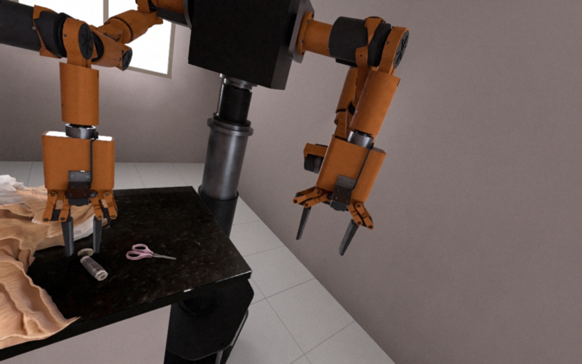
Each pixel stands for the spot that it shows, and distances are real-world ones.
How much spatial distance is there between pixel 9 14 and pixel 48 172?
199 millimetres

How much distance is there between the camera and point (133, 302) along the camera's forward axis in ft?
1.304

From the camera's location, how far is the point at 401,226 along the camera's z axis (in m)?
1.566

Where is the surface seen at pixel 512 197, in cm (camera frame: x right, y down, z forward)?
(102.3, 7.2, 116.2)

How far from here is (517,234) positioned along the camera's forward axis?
3.784 ft

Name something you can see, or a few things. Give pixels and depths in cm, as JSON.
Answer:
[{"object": "grey thread spool", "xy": [92, 267], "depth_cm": 41.7}, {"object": "pink scissors", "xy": [140, 253], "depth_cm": 48.2}]

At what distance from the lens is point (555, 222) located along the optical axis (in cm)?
106.1

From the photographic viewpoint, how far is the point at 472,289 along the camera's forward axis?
4.246 feet

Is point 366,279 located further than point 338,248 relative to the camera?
No

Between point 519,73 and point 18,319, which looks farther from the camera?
point 519,73

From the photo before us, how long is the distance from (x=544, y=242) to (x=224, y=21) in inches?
59.72

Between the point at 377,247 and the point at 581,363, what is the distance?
3.123ft

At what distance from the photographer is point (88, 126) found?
1.263ft

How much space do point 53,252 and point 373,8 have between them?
1.998 meters

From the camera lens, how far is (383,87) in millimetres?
337

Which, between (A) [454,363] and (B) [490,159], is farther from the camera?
(A) [454,363]

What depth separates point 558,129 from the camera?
41.08 inches

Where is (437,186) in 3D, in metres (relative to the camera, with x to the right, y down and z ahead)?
(0.816, 0.027, 1.402)
